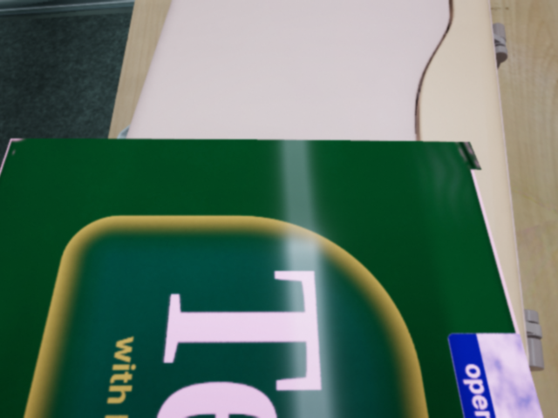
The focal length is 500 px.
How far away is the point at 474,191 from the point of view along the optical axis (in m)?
0.076

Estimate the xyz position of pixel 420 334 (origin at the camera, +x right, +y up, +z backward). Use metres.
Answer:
(0.018, -0.016, -0.064)

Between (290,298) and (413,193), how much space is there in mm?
25

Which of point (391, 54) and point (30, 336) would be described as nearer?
point (30, 336)

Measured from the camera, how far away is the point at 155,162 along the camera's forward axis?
3.04 inches

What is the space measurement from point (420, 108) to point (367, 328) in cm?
14.5

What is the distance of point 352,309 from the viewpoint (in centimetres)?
6.6

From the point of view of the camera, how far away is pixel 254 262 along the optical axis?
0.225 feet

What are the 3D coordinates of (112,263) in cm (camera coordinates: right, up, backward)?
(-2.3, -0.7, -6.8)

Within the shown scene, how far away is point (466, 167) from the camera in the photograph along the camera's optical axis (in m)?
0.079

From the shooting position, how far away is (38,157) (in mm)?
77

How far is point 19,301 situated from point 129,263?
0.015 m

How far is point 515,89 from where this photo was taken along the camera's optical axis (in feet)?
1.278

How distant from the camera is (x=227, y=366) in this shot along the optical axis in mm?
61

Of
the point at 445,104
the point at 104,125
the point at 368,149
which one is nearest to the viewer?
the point at 368,149

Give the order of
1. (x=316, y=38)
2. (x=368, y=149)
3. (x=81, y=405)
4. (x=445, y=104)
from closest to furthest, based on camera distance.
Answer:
(x=81, y=405)
(x=368, y=149)
(x=445, y=104)
(x=316, y=38)

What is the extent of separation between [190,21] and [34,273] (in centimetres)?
18.8

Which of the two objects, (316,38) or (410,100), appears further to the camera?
(316,38)

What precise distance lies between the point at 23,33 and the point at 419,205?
1.541 meters

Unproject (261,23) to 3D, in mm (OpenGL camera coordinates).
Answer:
(-8, 83, -225)

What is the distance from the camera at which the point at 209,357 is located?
62mm

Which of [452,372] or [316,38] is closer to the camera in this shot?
[452,372]
